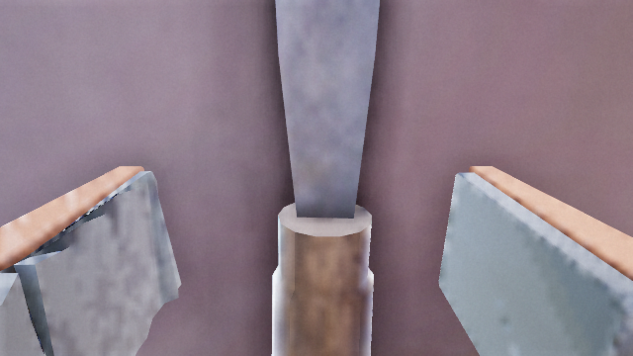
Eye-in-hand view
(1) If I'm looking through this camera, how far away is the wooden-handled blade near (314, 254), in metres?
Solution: about 0.069 m
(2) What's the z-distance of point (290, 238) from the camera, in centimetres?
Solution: about 7.2 cm
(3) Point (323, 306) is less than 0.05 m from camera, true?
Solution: no
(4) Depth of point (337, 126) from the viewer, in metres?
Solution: about 0.071 m
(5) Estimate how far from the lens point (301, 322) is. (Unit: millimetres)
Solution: about 74 mm
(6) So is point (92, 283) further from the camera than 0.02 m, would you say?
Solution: yes
